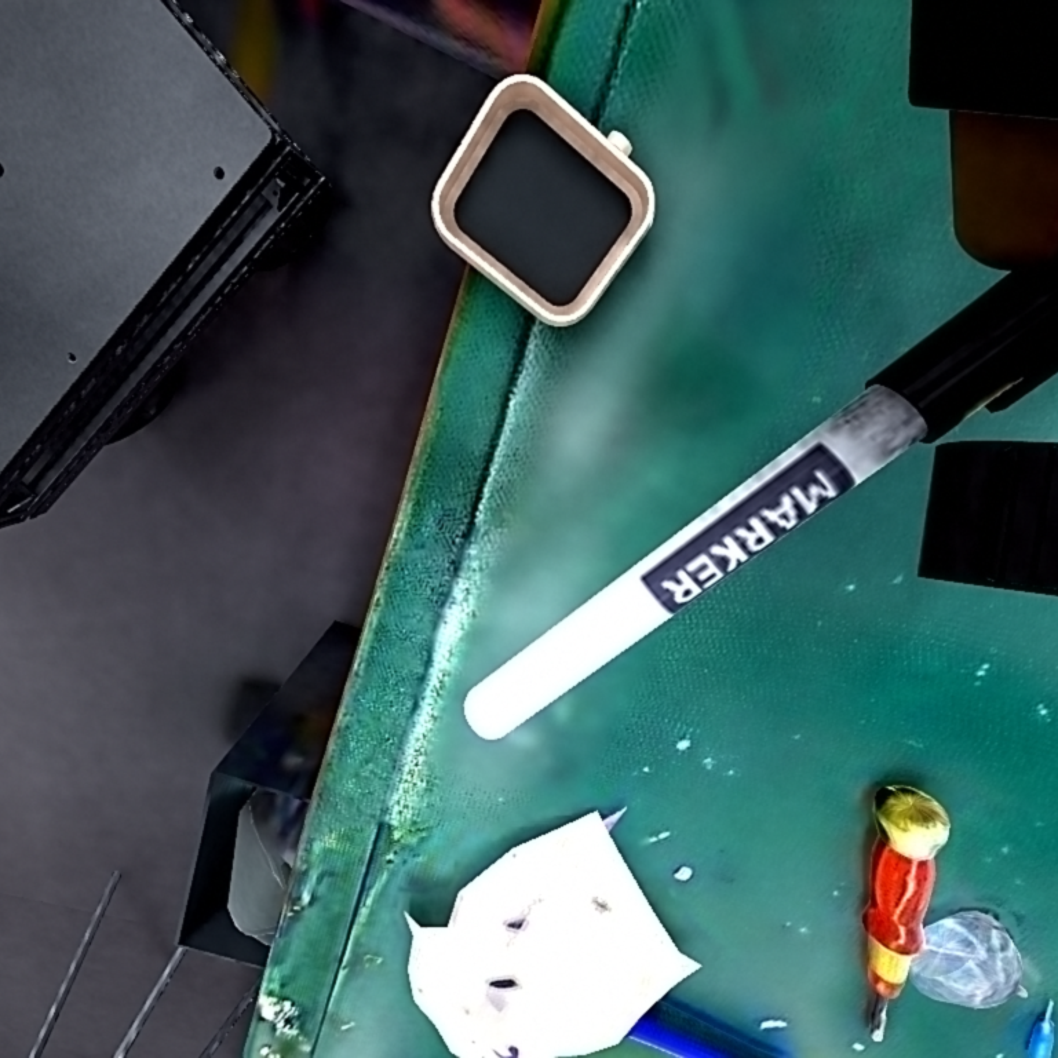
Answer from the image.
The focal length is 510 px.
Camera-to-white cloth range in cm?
It's about 18.4 cm away.

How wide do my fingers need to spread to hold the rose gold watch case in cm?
The rose gold watch case: about 4.4 cm.

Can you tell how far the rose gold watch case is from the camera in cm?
Roughly 11.9 cm from the viewpoint.

